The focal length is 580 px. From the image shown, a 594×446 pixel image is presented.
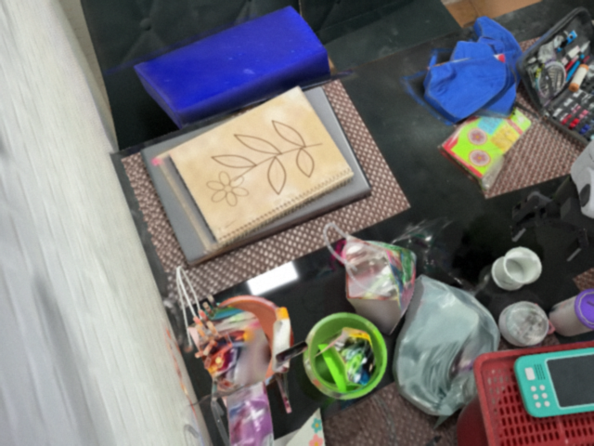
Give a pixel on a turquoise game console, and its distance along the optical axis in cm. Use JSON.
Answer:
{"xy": [559, 377], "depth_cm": 86.0}

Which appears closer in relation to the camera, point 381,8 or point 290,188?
point 290,188

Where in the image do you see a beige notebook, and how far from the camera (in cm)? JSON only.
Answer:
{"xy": [277, 149], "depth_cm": 107.0}

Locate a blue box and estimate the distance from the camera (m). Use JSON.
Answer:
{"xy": [212, 74], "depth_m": 1.124}

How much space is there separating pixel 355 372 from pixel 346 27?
106.6cm

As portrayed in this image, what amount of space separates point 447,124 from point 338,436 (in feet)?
2.04

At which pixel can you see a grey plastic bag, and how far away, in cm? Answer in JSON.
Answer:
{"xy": [441, 331], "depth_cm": 95.4}

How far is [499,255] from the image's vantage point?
107.4 cm

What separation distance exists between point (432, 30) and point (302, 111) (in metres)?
0.71

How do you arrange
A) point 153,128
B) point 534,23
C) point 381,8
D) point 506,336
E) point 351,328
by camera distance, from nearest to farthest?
point 351,328, point 506,336, point 534,23, point 153,128, point 381,8

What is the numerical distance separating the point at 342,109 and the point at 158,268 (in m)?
0.47

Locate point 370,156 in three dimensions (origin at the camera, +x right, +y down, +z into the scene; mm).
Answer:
(142, -127, 1123)

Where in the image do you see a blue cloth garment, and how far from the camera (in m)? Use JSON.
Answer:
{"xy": [468, 93], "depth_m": 1.136}

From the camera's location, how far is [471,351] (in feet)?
3.20

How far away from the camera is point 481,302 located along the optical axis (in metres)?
1.04

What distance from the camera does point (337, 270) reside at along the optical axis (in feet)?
3.44

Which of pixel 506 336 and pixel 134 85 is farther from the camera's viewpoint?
pixel 134 85

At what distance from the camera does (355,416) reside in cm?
97.0

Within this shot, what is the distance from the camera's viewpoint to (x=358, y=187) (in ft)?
3.53

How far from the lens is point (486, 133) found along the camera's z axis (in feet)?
3.76

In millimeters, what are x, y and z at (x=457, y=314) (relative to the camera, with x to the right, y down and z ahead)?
(261, 149, 952)

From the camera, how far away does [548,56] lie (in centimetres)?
112.9
